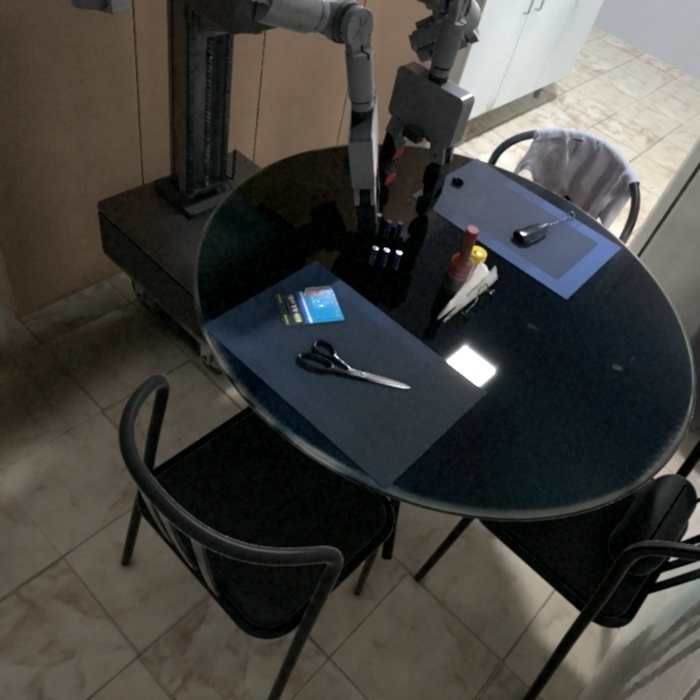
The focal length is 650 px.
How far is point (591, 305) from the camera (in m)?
1.454
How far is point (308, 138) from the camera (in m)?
2.504
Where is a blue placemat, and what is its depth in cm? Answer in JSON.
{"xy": [360, 413], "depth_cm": 113.4}
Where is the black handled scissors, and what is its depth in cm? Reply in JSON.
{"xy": [357, 373], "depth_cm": 118.5}
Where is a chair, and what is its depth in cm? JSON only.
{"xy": [630, 224], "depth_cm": 173.2}
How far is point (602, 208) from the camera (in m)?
1.861
